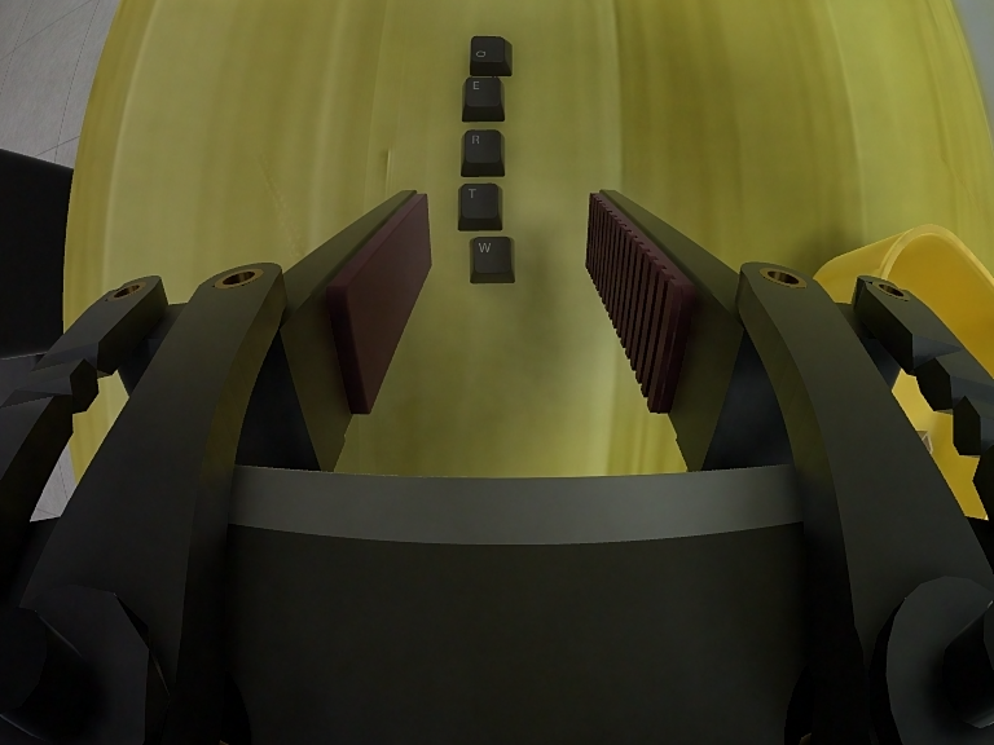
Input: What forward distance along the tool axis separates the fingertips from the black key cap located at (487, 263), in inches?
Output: 1.6
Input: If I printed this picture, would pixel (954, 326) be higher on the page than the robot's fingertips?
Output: No
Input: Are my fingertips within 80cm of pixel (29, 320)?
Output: Yes
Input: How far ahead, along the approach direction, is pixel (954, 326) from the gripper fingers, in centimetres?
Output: 3.3
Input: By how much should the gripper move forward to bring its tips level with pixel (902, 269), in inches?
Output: 1.4
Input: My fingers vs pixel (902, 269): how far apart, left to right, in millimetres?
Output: right 189
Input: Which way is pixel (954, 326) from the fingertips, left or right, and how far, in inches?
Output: right 9.8
